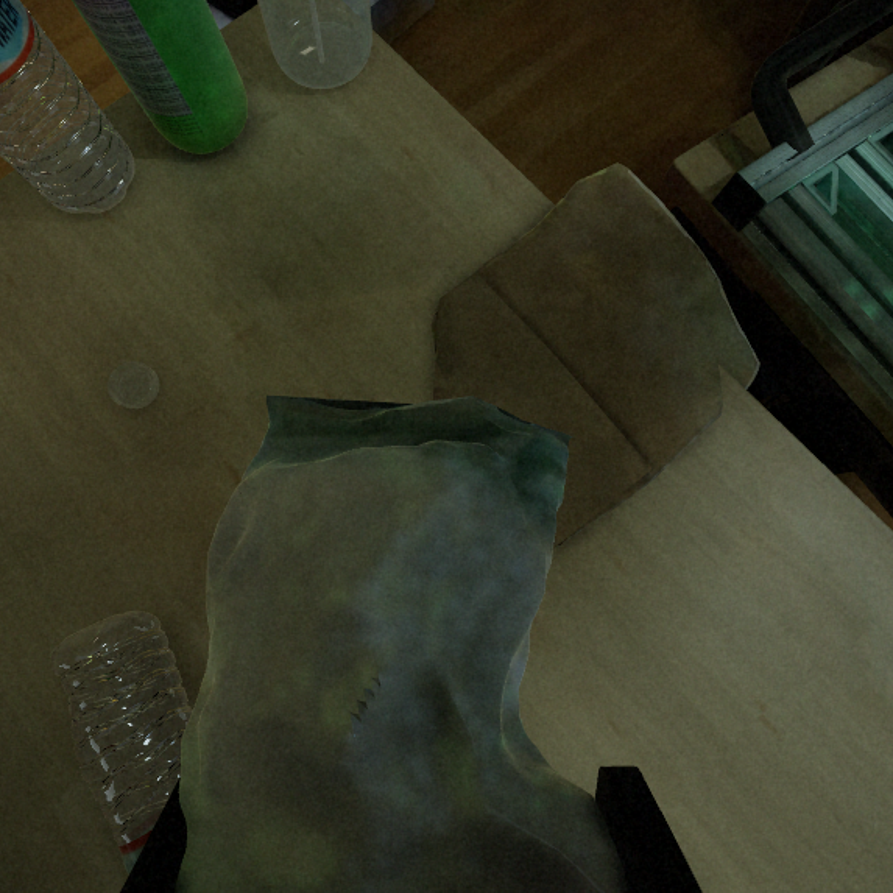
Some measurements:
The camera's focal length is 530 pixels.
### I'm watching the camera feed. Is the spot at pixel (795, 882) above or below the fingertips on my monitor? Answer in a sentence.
In the image, the spot at pixel (795, 882) is below the fingertips.

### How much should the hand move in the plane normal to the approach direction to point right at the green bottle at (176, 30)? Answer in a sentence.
To center the green bottle at (176, 30) on the tool axis, the gripper moves 128 millimetres to the left and 238 millimetres up.

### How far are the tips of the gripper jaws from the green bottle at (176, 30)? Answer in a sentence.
From the end effector fingertips to the green bottle at (176, 30) it is 364 millimetres.

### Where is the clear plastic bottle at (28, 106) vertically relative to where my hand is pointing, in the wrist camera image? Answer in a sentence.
Aligning the fingers with the clear plastic bottle at (28, 106), as seen in the wrist camera, takes a vertical move of 195 millimetres up.

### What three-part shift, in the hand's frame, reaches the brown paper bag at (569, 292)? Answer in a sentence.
My fingers reach the brown paper bag at (569, 292) once I move 100 millimetres to the right, 103 millimetres up and 264 millimetres forward.

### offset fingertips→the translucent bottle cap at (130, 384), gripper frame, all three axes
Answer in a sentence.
The hand-frame displacement from the fingertips to the translucent bottle cap at (130, 384) is 180 millimetres to the left, 46 millimetres up and 249 millimetres forward.

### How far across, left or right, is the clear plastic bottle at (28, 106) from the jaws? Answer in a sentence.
I need to move sideways to line up with the clear plastic bottle at (28, 106), and the move is 201 millimetres to the left.

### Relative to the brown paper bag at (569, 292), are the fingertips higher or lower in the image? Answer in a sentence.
The fingertips are lower in the image.

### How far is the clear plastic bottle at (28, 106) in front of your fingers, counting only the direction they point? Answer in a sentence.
The forward distance from the fingertips along the tool axis to the clear plastic bottle at (28, 106) is 224 millimetres.

